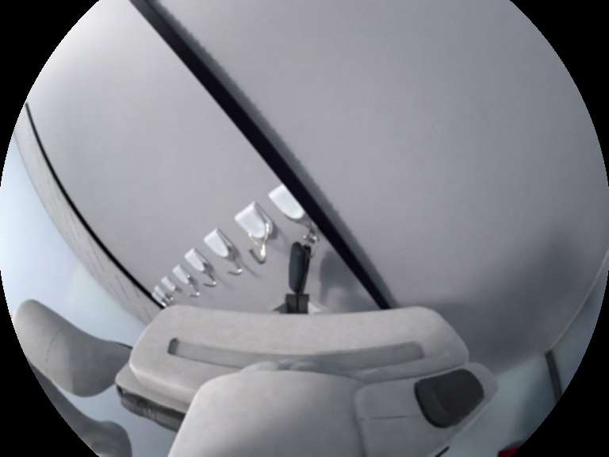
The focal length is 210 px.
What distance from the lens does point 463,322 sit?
0.23 m

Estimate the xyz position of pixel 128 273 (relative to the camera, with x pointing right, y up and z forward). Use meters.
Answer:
(-0.389, -0.099, 0.346)

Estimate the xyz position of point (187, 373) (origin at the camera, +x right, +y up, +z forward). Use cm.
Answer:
(-5.5, -6.9, 7.3)

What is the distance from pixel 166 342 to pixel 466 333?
1.313 ft

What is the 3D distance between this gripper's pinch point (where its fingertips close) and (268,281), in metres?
0.07

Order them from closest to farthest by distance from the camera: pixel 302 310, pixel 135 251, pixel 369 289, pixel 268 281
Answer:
pixel 302 310, pixel 369 289, pixel 268 281, pixel 135 251

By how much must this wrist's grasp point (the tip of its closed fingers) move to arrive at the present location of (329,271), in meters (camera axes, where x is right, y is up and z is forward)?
(0.031, 0.021, 0.025)

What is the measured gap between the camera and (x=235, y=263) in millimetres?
223

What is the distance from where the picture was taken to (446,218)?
0.15 meters

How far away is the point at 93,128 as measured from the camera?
0.16 metres

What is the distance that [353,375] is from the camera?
0.257 ft

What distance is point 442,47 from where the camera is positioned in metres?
0.08

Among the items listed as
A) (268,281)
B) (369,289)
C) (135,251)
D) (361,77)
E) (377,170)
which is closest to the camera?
(361,77)

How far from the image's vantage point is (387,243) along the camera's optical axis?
17.8 centimetres

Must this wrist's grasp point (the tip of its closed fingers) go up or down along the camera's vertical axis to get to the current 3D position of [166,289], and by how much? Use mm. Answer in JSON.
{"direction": "down", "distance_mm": 50}

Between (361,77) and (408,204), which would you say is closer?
(361,77)

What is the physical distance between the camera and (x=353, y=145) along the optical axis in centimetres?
13.6

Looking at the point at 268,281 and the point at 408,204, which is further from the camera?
the point at 268,281

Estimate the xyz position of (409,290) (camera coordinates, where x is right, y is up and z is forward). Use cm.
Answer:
(11.7, -6.9, 20.9)

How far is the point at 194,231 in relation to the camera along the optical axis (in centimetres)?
21.8

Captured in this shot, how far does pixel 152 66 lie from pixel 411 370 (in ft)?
0.91

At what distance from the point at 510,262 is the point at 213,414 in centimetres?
28.8

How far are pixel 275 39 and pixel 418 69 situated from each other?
95 mm

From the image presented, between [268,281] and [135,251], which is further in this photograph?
[135,251]

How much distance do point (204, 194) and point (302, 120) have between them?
0.12 m

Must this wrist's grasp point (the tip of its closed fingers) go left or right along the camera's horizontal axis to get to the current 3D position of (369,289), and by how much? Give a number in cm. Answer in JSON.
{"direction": "right", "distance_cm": 7.0}

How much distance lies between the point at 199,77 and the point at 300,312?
20.1 centimetres
